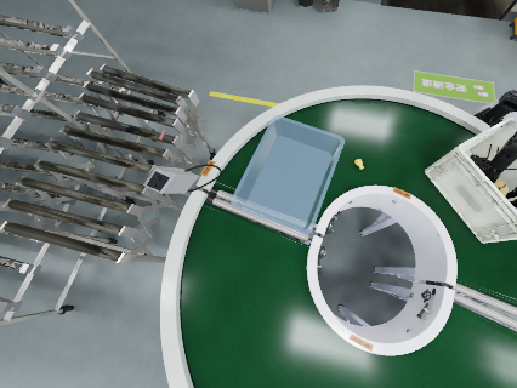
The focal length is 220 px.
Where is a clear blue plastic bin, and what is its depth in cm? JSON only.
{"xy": [295, 163], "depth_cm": 106.5}
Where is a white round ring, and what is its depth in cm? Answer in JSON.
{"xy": [408, 212], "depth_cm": 104.0}
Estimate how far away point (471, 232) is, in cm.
96.2
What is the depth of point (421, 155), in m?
1.083
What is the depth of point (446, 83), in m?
2.265
